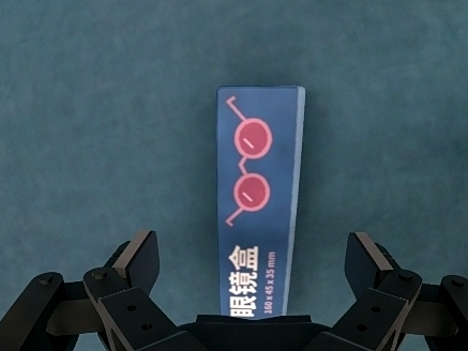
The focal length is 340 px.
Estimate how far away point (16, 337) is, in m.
0.067
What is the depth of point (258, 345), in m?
0.076
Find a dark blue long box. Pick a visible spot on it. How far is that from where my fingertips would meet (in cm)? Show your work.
Where the fingertips would meet: at (252, 246), depth ≈ 15.4 cm
Dark blue long box: at (256, 151), depth ≈ 18.1 cm
Forward = object depth - fingertip depth = 18.1 - 15.4 = 2.7 cm
Right of the fingertips ≈ 0.2 cm
Down from the fingertips ≈ -4.7 cm
Total distance = sqrt(forward^2 + right^2 + down^2) = sqrt(2.7^2 + 0.2^2 + (-4.7)^2) = 5.4 cm
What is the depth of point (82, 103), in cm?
20.6
